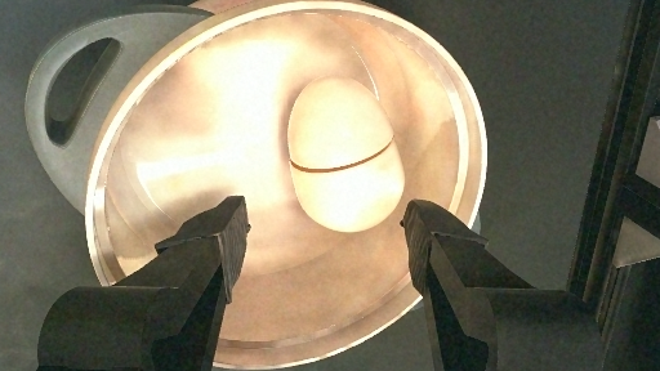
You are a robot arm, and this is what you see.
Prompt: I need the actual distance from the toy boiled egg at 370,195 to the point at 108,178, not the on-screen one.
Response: ~8.4 cm

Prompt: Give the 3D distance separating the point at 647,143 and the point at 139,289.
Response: ~22.4 cm

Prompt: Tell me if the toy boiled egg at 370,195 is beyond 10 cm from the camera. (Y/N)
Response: Y

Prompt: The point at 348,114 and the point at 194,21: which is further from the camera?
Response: the point at 348,114

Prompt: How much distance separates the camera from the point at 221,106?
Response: ~20.6 cm

